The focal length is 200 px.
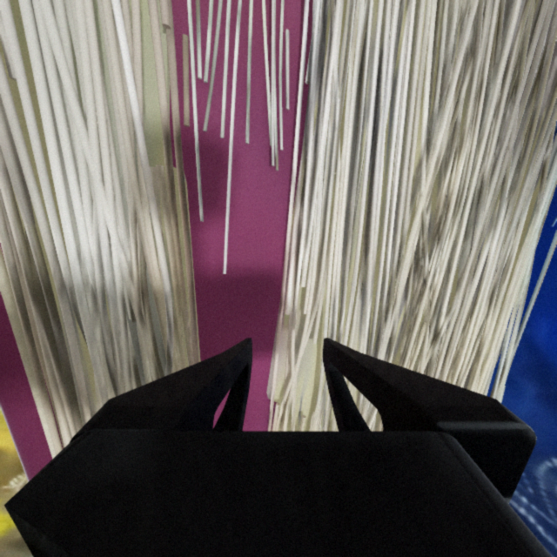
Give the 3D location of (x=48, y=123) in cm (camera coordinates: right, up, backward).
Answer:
(-9.6, 6.5, -8.4)

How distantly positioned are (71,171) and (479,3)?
0.220 m

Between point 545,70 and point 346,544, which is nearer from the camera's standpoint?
point 346,544

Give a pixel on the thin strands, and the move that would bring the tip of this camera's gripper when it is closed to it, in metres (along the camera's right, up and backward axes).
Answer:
[416,18], offset (0.073, 0.188, 0.002)

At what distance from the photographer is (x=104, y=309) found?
0.355ft

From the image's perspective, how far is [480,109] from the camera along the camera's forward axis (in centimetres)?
11.6

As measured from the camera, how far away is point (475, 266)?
14.3 centimetres

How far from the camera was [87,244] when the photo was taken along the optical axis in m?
0.099

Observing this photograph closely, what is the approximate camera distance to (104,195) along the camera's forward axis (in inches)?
3.75

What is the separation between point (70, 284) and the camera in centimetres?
10.2

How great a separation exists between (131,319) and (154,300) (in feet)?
0.054

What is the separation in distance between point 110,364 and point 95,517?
0.116 metres

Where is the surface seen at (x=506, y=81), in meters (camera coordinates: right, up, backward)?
(0.128, 0.110, -0.113)

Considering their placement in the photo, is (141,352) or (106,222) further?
(141,352)

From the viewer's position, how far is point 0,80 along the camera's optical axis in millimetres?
79

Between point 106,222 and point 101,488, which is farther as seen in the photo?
point 106,222

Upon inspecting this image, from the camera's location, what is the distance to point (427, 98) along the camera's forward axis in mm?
117

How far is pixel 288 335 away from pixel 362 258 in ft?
0.267
